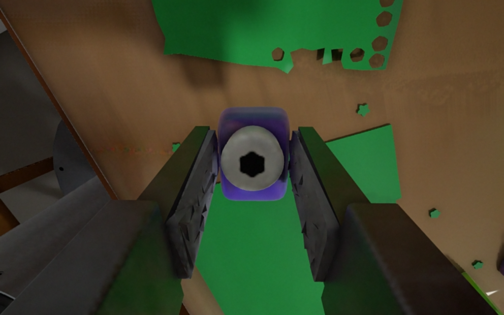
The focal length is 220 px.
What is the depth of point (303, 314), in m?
0.190
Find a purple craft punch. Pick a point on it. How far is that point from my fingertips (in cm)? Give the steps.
Where the fingertips would meet: at (253, 150), depth ≈ 7.2 cm
Purple craft punch: at (256, 145), depth ≈ 5.2 cm
Forward = object depth - fingertip depth = 5.2 - 7.2 = -2.0 cm
Right of the fingertips ≈ 0.1 cm
Down from the fingertips ≈ 0.0 cm
Total distance = sqrt(forward^2 + right^2 + down^2) = sqrt((-2.0)^2 + 0.1^2 + 0.0^2) = 2.0 cm
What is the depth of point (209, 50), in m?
0.124
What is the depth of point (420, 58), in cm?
12.4
